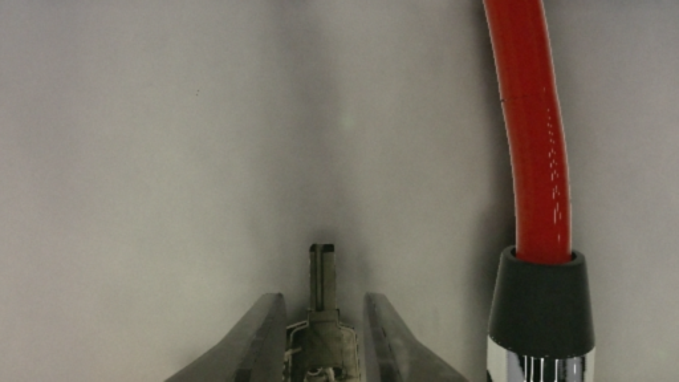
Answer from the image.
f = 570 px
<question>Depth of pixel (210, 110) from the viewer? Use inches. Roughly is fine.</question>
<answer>6in</answer>
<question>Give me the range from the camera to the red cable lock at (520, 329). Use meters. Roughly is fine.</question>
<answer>0.14m</answer>
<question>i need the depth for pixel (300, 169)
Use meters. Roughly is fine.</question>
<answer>0.15m</answer>
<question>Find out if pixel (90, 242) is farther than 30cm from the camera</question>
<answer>no</answer>
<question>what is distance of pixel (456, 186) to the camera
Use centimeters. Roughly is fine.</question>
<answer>15cm</answer>
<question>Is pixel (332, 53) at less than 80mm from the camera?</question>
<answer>no</answer>
